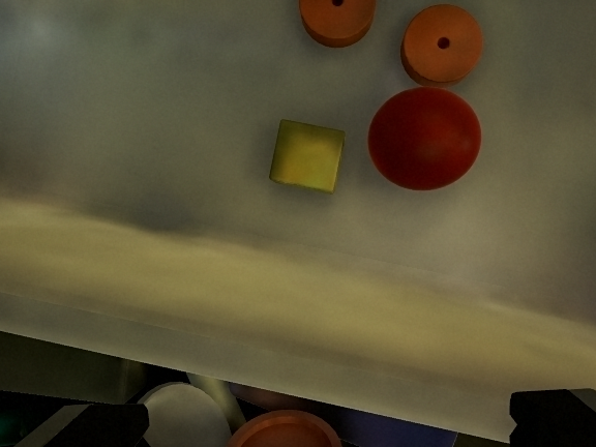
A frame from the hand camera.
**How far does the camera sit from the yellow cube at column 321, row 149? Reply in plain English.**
Maybe 184 millimetres.

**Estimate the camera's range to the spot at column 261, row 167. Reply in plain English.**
The camera is 204 millimetres from the spot at column 261, row 167.

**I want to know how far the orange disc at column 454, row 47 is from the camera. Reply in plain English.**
It's about 182 millimetres away.

